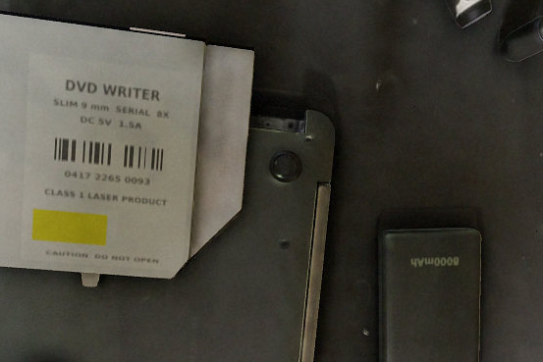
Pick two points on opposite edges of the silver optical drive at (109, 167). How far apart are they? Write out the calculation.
Actual size ≈ 12.6 cm
Endpoints: (101, 273), (122, 26)
Size in pixels = √((122 − 101)² + (273 − 26)²) = 248 px
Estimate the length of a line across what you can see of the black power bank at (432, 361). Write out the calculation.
Actual size ≈ 6.3 cm
Endpoints: (379, 361), (479, 361)
Size in pixels = 479 − 379 = 100 px
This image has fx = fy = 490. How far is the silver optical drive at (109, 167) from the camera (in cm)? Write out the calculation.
Depth = focal length × actual size ÷ size in pixels = 490 × 12.6 ÷ 248 = 24.9 cm
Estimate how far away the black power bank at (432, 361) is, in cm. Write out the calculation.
Depth = focal length × actual size ÷ size in pixels = 490 × 6.3 ÷ 100 = 30.9 cm
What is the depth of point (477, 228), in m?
0.31
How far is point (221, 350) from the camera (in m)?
0.28
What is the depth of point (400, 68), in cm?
29.7
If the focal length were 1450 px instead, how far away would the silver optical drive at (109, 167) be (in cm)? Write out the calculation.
Depth = focal length × actual size ÷ size in pixels = 1450 × 12.6 ÷ 248 = 73.7 cm
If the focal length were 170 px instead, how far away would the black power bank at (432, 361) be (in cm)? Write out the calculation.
Depth = focal length × actual size ÷ size in pixels = 170 × 6.3 ÷ 100 = 10.7 cm
